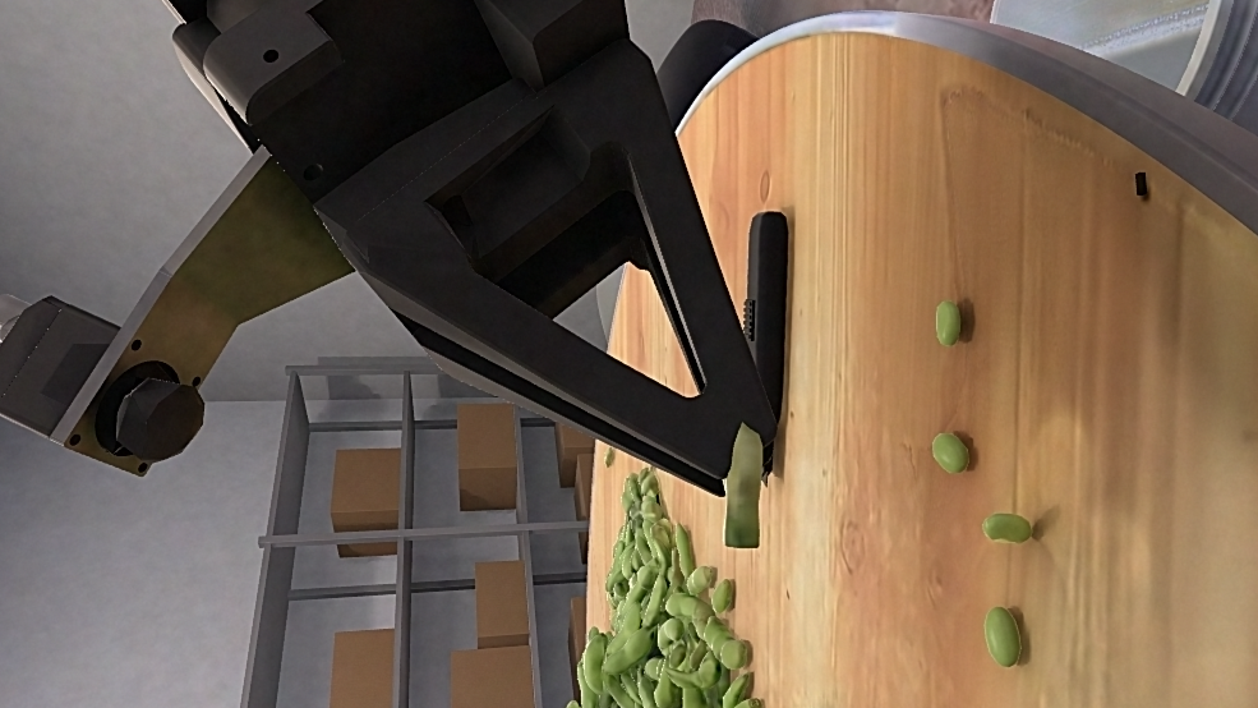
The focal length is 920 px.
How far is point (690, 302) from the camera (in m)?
0.173
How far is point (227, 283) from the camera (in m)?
0.193
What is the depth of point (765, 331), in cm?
36.6
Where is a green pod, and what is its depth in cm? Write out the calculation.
Position in the image: (743, 509)
Edges: (740, 548), (744, 423)
Apparent span = √((744 - 740)² + (548 - 423)²) = 125 px
Physical span ≈ 2.3 cm
Distance = focal length · physical span / apparent span = 920 · 2.3 / 125 = 16.9 cm
